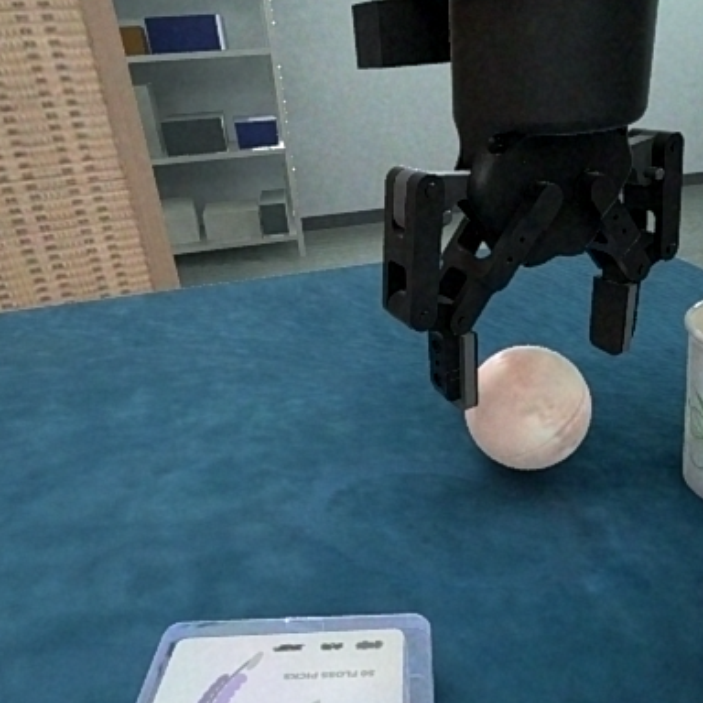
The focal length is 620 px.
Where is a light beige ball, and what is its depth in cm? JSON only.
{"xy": [515, 429], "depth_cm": 28.4}
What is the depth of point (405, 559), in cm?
26.6
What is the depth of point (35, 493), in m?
0.320
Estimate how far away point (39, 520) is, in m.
0.301
